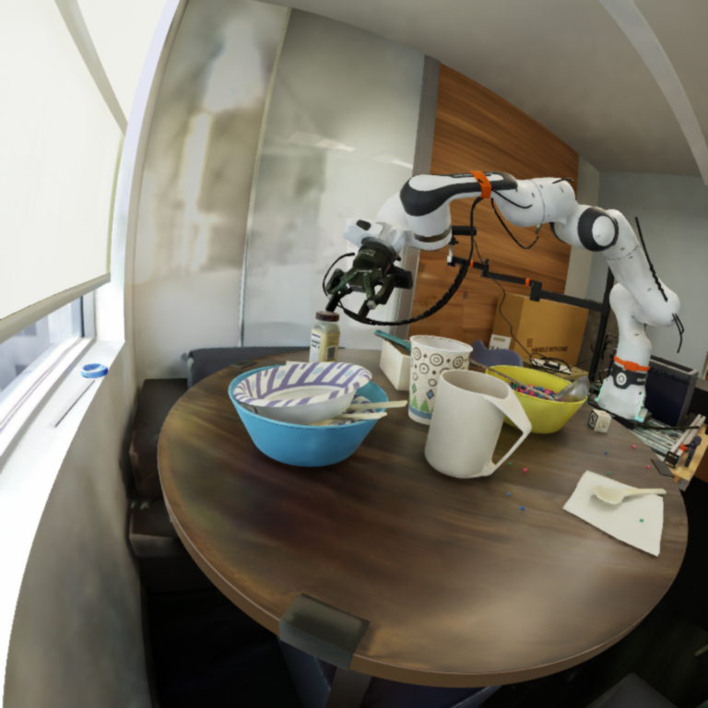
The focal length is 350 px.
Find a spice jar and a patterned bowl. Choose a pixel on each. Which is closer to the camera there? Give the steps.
Spice jar: at (319, 351), depth ≈ 66.1 cm
Patterned bowl: at (274, 395), depth ≈ 41.6 cm
Depths: 41.6 < 66.1
Closer: patterned bowl
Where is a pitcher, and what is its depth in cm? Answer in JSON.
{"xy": [462, 395], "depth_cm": 33.0}
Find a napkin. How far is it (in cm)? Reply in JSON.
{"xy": [630, 525], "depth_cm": 25.5}
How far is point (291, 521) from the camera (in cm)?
26.8
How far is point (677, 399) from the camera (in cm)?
79.0
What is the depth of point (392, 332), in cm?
222.9
